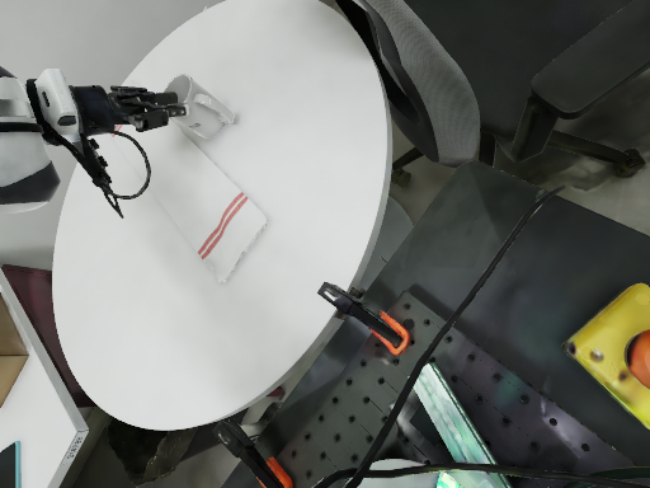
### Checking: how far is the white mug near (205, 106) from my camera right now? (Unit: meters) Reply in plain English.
I'd say 0.699 metres.

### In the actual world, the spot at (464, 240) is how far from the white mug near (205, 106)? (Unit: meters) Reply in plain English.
About 0.546 metres.

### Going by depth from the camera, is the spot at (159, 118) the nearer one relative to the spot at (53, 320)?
Yes.

